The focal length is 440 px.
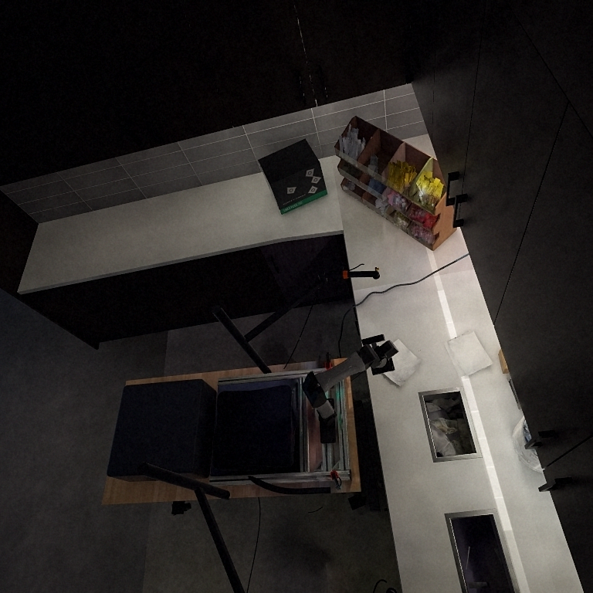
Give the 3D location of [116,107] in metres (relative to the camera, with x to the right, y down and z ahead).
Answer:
(-0.826, -0.865, 2.001)

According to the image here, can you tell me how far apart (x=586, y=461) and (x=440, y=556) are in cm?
96.3

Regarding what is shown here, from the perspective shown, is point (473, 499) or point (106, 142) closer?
point (473, 499)

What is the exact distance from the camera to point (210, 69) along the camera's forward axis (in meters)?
1.88

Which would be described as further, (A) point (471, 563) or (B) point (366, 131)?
(B) point (366, 131)

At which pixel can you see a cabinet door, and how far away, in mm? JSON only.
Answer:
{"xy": [504, 188], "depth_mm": 1028}

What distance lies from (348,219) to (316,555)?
1.88 m

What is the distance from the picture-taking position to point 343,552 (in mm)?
2403

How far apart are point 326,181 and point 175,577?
248.9 cm

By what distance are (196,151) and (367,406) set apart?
1904mm

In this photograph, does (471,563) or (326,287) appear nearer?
(471,563)

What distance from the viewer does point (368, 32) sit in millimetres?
1787

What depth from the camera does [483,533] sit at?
1.89 metres

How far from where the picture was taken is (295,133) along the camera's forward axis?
8.470ft

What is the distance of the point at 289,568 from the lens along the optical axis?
2.43 meters

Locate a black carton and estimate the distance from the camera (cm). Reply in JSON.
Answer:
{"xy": [286, 176], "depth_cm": 238.4}

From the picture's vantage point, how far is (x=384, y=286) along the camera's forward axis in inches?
86.29

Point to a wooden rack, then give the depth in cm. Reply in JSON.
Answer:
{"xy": [393, 174], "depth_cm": 210.2}

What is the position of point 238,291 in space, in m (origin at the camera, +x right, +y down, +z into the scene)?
(-0.391, -0.034, 2.969)

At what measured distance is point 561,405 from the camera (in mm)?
919
